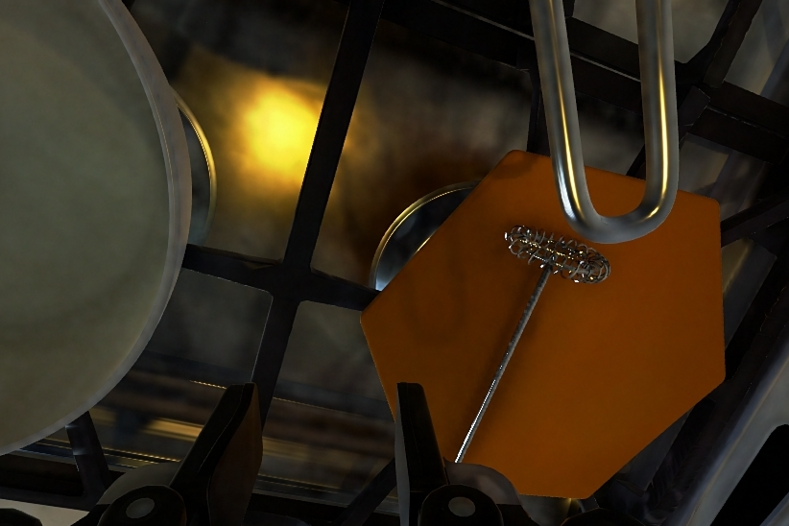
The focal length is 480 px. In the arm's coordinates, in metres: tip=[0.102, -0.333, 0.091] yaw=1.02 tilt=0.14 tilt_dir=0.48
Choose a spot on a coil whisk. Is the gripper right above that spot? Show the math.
Coil whisk: at (585, 264)
Where the gripper would land: (317, 284)
Offset right in the picture ≈ 0.103 m
Offset up in the picture ≈ 0.018 m
Picture right, in the arm's axes = (cos(yaw), sin(yaw)) = (cos(1.02), sin(1.02)) = (0.523, 0.852)
Picture up, in the arm's axes = (-sin(yaw), cos(yaw)) = (-0.852, 0.523)
Move = offset right · picture right + offset up · picture up = 0.103 · (0.523, 0.852) + 0.018 · (-0.852, 0.523) = (0.039, 0.097) m
Target = tip + move = (0.102, -0.333) + (0.039, 0.097) = (0.141, -0.236) m
Length of the move = √(0.039² + 0.097²) = 0.105 m
Lined up (within 0.02 m)? 0.105 ≥ 0.02, so no
